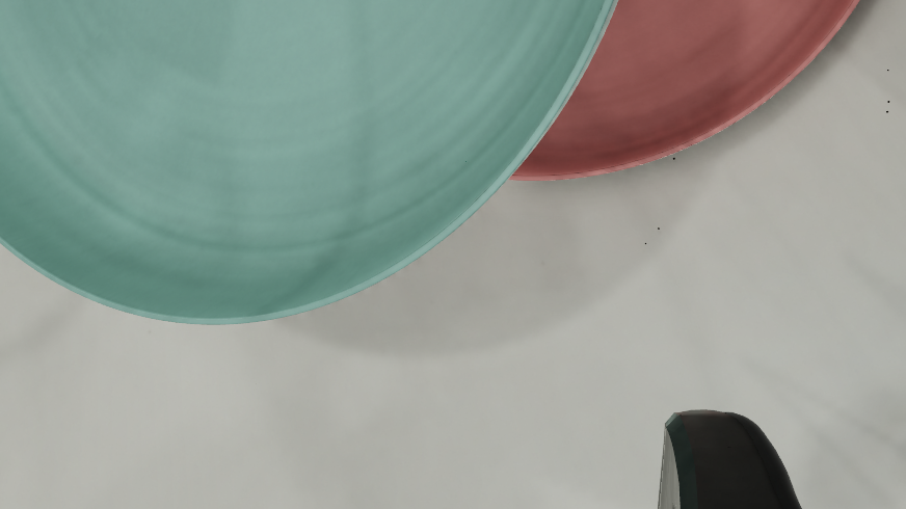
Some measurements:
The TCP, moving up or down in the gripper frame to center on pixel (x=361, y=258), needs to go 1.7 inches down.
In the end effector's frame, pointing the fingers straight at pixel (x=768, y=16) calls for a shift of 2.6 inches to the right and 1.0 inches down.
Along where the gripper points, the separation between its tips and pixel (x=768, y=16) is 10.7 inches.
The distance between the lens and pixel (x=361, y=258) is 10.6 inches.
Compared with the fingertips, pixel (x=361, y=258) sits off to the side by 1.9 inches to the left.
